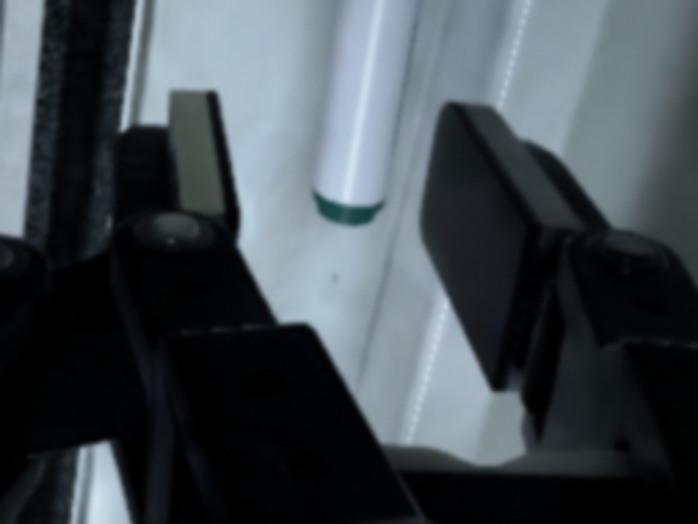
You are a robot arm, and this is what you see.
Could you tell me how far apart the spot at pixel (544, 125) and the spot at pixel (20, 100) really are? Reply in plain English. -> The spot at pixel (20, 100) lies at a distance from the spot at pixel (544, 125) of about 51.1 cm.
How much more remote from the camera is the spot at pixel (547, 42) than the spot at pixel (4, 448)? Reply in plain English. -> From the viewpoint, the spot at pixel (547, 42) is farther than the spot at pixel (4, 448) by approximately 13.4 cm.
Tell me which of the spot at pixel (635, 470) and the spot at pixel (379, 125) is more distant from the lens. Reply in plain English. -> Depth comparison of the spot at pixel (635, 470) and the spot at pixel (379, 125): the farther is the spot at pixel (379, 125).
Let me know the depth of the spot at pixel (544, 125). Reply in plain English. -> The distance between the camera and the spot at pixel (544, 125) comes out to 25.3 cm.
Tell me if the spot at pixel (20, 100) is beyond 200 cm from the camera. -> Nope
